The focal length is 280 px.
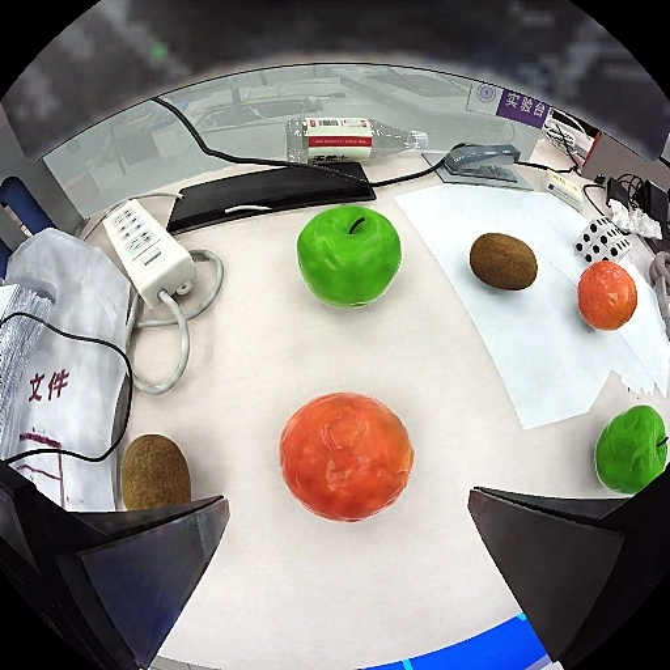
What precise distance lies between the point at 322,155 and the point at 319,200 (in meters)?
0.07

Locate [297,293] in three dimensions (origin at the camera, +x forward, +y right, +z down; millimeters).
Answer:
(247, -33, -37)

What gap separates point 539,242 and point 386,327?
0.26 meters

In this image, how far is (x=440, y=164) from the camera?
337 millimetres

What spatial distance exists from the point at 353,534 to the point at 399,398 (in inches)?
4.18

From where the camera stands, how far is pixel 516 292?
24.8 cm

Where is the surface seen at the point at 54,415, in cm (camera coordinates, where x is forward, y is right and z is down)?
(15.5, -25.2, 7.2)

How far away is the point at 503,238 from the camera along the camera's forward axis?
0.21 meters

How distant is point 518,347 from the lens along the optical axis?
220mm

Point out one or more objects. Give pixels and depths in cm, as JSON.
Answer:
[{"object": "green apple", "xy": [617, 452], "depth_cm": 12.8}, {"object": "water bottle", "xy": [300, 148], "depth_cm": 29.3}, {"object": "brown kiwi", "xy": [517, 262], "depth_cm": 20.5}, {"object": "black cable", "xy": [270, 162], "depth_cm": 24.7}, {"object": "orange-red fruit", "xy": [335, 449], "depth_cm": 11.9}]

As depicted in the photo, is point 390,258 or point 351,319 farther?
point 351,319

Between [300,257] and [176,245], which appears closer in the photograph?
[300,257]

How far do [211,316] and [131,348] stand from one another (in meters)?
0.09

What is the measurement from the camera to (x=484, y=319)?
23.3 cm

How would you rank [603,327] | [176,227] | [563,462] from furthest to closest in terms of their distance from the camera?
[176,227]
[603,327]
[563,462]

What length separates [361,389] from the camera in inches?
8.19

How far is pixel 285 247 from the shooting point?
0.892 feet

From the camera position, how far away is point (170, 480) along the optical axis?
136 millimetres
